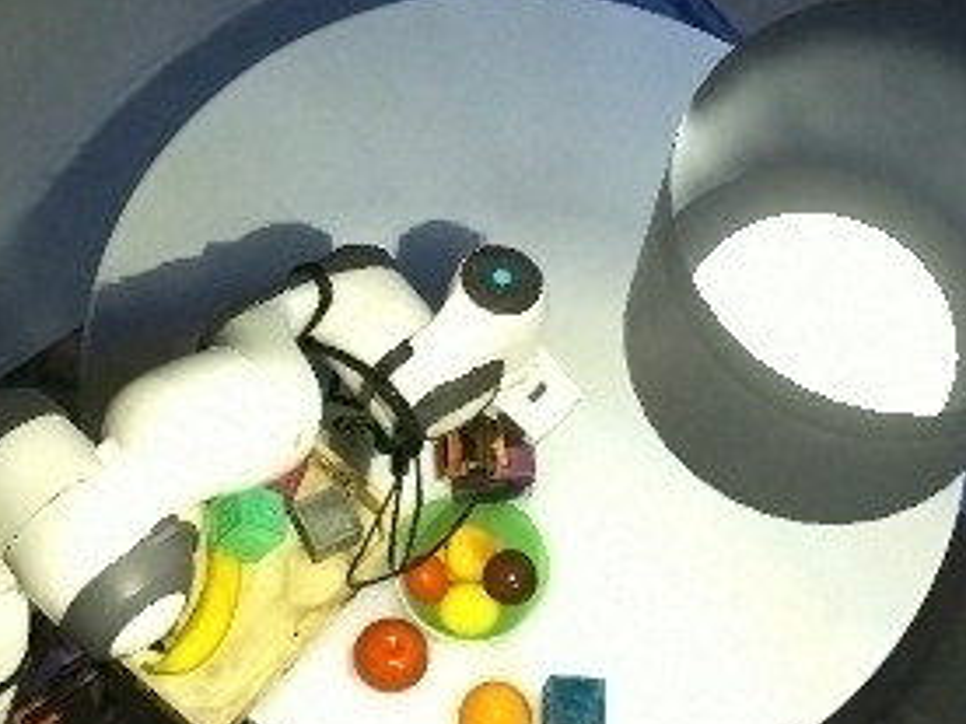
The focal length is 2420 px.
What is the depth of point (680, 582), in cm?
241.6
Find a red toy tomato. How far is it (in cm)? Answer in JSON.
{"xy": [397, 652], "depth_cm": 231.2}
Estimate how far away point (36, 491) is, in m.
1.721
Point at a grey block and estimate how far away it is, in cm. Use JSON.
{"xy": [320, 529], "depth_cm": 236.3}
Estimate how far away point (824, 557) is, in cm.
242.8
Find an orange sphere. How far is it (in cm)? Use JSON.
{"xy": [484, 718], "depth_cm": 229.5}
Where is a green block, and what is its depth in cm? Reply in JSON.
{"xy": [257, 536], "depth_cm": 234.5}
